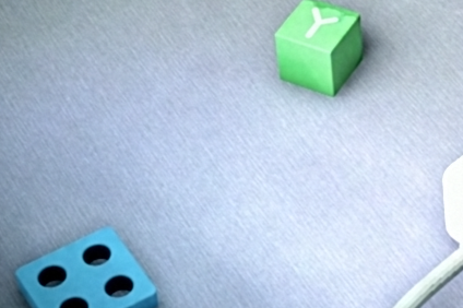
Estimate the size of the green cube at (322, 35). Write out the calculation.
True size: about 4.0 cm
Edges: (305, 88), (332, 5)
Size in pixels = sqrt((332 - 305)^2 + (88 - 5)^2) = 87 px
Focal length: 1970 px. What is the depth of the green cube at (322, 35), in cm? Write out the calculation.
Depth = focal length * true size / size in pixels = 1970 * 4.0 / 87 = 90.6 cm
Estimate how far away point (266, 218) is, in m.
0.846
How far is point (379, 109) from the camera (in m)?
0.893
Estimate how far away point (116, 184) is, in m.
0.867
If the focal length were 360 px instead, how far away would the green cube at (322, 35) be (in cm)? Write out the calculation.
Depth = focal length * true size / size in pixels = 360 * 4.0 / 87 = 16.6 cm
